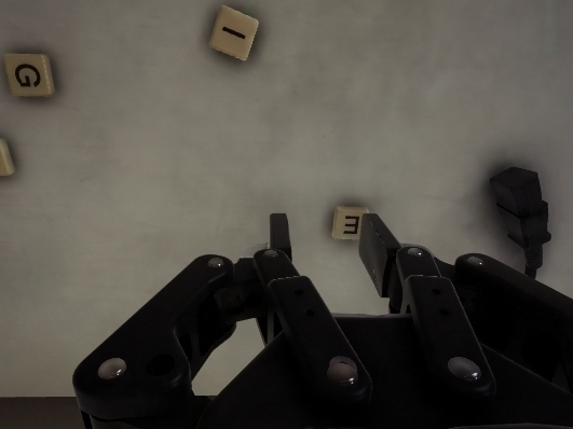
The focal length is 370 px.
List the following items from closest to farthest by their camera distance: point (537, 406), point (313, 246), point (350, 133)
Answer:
point (537, 406)
point (350, 133)
point (313, 246)

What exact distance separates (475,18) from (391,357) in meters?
0.180

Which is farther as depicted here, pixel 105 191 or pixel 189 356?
pixel 105 191

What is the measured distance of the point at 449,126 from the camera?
20.7cm

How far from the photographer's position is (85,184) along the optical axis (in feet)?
0.663

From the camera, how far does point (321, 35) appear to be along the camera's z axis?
7.29 inches

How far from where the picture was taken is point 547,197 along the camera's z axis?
0.227 meters

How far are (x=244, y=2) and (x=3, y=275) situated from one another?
20.7cm

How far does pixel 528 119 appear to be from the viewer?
209 mm

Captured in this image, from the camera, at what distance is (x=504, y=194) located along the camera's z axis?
20.9 cm

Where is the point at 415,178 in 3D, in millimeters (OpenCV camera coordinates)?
(74, -21, 216)

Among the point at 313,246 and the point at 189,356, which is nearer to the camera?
the point at 189,356

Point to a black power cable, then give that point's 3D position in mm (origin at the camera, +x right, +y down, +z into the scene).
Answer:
[526,185], at (123, -15, 194)

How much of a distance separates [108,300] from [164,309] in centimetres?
15.7

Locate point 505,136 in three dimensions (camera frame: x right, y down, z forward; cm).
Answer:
(12.2, -4.4, 21.1)

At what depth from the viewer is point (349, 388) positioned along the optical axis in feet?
0.230

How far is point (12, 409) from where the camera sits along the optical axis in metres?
0.312

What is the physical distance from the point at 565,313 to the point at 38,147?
234mm
